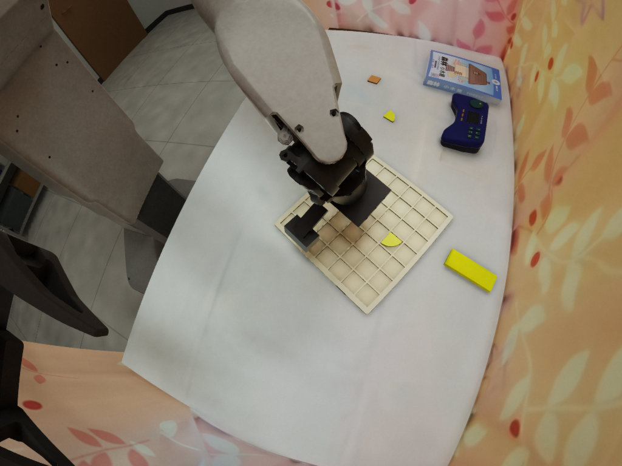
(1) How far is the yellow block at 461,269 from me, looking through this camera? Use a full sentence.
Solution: The distance from the camera to the yellow block at 461,269 is 40.8 centimeters.
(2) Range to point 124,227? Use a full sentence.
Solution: Point 124,227 is at a depth of 86.9 centimeters.
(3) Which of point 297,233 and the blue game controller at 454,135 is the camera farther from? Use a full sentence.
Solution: Given point 297,233 and the blue game controller at 454,135, the farther one from the lens is the blue game controller at 454,135.
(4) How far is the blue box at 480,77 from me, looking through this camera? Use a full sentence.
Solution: In this image, the depth of the blue box at 480,77 is roughly 53.0 centimeters.
